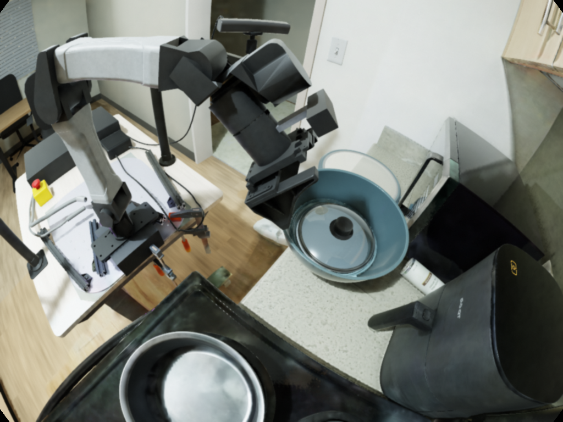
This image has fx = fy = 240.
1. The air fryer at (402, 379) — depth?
Close to 298 millimeters.
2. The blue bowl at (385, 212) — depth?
Close to 552 millimeters.
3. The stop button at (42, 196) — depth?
Close to 560 millimeters.
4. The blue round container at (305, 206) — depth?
Close to 579 millimeters.
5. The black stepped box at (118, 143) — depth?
Close to 760 millimeters.
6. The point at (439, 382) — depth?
Close to 221 millimeters.
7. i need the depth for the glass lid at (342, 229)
Depth: 497 millimeters.
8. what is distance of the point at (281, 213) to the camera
Roughly 330 millimeters from the viewpoint.
